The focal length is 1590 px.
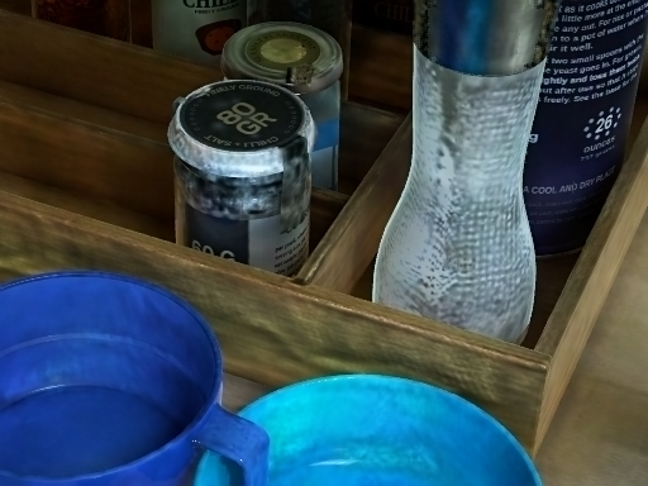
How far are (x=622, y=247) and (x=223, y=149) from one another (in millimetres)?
190

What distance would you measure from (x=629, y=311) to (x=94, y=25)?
11.10 inches

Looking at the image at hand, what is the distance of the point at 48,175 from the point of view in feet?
2.295

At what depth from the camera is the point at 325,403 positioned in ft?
1.862

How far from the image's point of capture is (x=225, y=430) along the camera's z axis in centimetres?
53.8

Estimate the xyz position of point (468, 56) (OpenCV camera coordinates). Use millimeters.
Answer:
(49, -64, 541)

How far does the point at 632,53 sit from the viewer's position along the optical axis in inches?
24.74

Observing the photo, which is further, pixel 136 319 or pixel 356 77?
pixel 356 77

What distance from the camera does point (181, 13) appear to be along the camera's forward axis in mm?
722

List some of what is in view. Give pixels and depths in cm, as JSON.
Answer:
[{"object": "salt grinder", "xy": [461, 177], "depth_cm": 57.6}]

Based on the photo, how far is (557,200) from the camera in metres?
0.656

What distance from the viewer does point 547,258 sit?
26.59 inches

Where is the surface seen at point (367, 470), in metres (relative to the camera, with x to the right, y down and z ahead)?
(0.016, 0.082, 0.577)

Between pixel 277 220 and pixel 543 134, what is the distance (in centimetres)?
11.5

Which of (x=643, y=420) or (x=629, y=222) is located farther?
(x=629, y=222)

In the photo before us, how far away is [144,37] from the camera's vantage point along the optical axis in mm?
802

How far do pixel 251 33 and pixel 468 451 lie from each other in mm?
206

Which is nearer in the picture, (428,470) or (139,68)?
(428,470)
